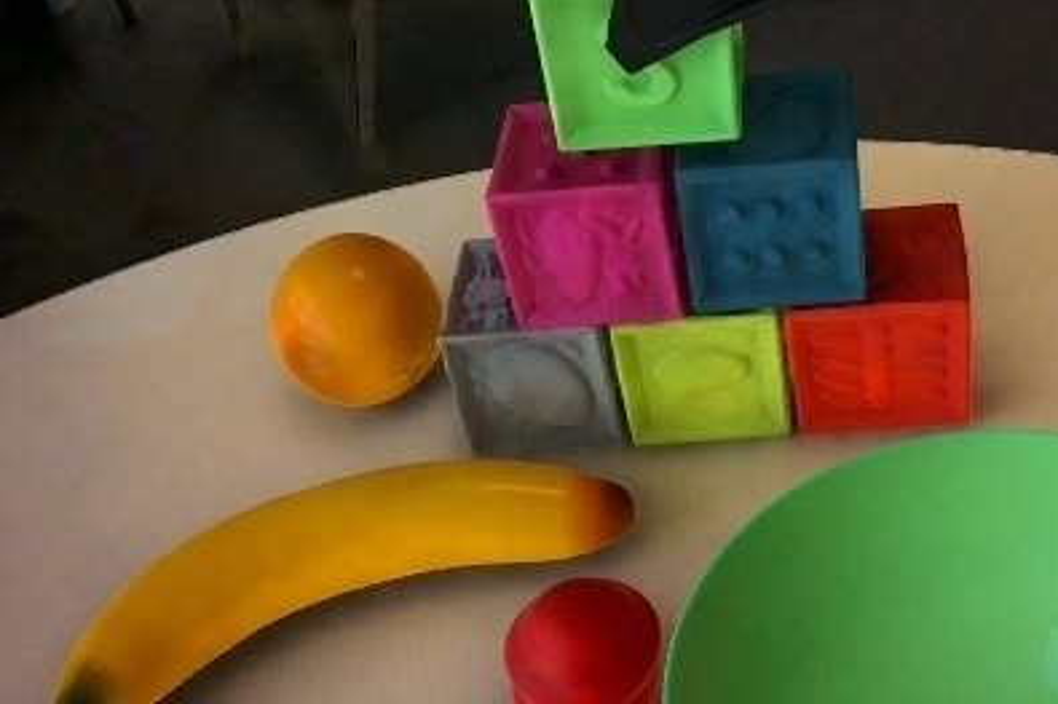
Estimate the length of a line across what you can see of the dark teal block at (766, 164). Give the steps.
Actual span ≈ 7.5 cm
Opposite edges: (760, 75), (777, 307)
Span in the image = √((777 − 760)² + (307 − 75)²) = 233 px
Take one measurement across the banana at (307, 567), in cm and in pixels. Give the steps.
Actual span ≈ 15.8 cm
Opposite edges: (72, 649), (583, 472)
Span in the image = √((583 − 72)² + (649 − 472)²) = 541 px
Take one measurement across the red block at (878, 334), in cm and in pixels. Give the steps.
Actual span ≈ 7.5 cm
Opposite edges: (870, 208), (884, 427)
Span in the image = √((884 − 870)² + (427 − 208)²) = 219 px
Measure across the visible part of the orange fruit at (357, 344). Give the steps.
Actual span ≈ 6.2 cm
Opposite edges: (357, 232), (357, 406)
Span in the image = 406 − 232 = 174 px
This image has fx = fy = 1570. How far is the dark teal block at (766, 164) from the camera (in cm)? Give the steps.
Distance = focal length × actual span ÷ span in the image = 1570 × 7.5 ÷ 233 = 50.5 cm
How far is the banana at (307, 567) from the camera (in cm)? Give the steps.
Distance = focal length × actual span ÷ span in the image = 1570 × 15.8 ÷ 541 = 45.9 cm
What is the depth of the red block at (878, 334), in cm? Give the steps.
Distance = focal length × actual span ÷ span in the image = 1570 × 7.5 ÷ 219 = 53.8 cm
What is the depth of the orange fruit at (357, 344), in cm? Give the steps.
Distance = focal length × actual span ÷ span in the image = 1570 × 6.2 ÷ 174 = 55.9 cm
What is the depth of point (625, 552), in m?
0.503
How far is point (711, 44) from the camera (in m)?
0.446
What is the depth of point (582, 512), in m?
0.486
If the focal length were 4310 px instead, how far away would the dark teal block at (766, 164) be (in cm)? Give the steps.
Distance = focal length × actual span ÷ span in the image = 4310 × 7.5 ÷ 233 = 138.7 cm
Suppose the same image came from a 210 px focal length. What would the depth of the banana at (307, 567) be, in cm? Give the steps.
Distance = focal length × actual span ÷ span in the image = 210 × 15.8 ÷ 541 = 6.1 cm
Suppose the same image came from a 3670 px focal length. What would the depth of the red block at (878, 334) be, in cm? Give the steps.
Distance = focal length × actual span ÷ span in the image = 3670 × 7.5 ÷ 219 = 125.7 cm
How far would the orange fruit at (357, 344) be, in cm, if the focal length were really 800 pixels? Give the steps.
Distance = focal length × actual span ÷ span in the image = 800 × 6.2 ÷ 174 = 28.5 cm
